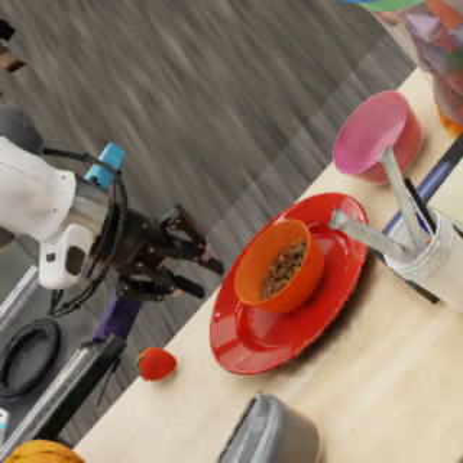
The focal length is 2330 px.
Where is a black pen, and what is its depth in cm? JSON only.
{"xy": [418, 200], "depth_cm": 252.4}
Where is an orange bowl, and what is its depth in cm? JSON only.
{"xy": [308, 269], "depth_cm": 276.4}
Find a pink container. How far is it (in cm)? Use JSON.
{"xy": [376, 113], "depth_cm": 286.3}
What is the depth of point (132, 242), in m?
2.703
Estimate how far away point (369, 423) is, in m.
2.580
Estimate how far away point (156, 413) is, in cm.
288.6
